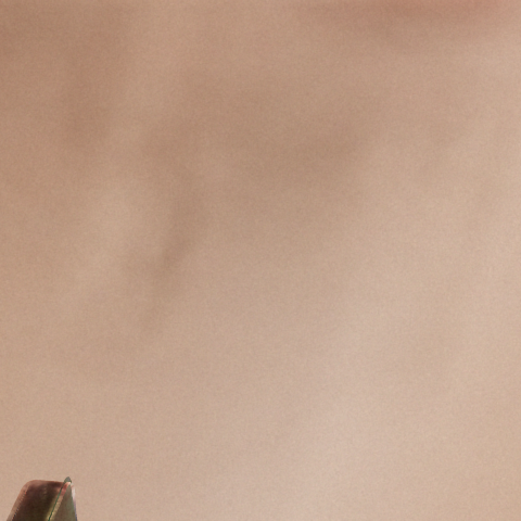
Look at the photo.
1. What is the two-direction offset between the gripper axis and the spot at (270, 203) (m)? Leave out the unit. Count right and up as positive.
(-0.016, +0.004)
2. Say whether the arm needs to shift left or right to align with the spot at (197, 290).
left
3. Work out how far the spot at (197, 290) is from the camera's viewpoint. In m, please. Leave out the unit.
0.271
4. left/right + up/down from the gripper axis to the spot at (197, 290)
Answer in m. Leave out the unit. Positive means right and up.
(-0.043, -0.024)
